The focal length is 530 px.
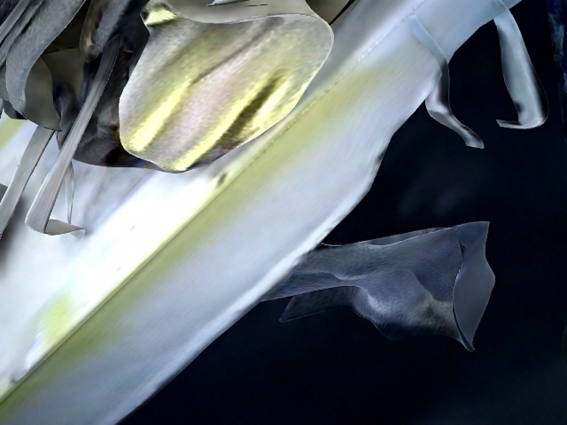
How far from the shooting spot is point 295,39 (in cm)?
34.0

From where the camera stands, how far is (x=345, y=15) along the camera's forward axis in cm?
37.2

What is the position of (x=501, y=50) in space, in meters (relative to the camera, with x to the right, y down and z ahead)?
(0.183, -0.136, 0.449)

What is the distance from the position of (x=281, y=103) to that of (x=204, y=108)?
0.172 ft

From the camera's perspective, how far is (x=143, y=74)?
0.325m

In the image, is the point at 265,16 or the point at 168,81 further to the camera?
the point at 168,81

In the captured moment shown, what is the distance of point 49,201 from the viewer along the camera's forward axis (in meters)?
0.333

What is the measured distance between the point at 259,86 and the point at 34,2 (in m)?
0.139

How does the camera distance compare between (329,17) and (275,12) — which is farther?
(329,17)

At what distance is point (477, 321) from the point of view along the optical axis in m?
0.622

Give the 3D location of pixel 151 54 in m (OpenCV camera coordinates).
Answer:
(-0.079, -0.095, 0.320)

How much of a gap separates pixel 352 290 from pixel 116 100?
519 millimetres

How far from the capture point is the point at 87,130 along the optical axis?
1.183 ft

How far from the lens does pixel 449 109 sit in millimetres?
451

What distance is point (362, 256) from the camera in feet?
1.728

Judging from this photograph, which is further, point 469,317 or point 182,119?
point 469,317

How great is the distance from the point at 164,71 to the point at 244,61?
0.166 feet
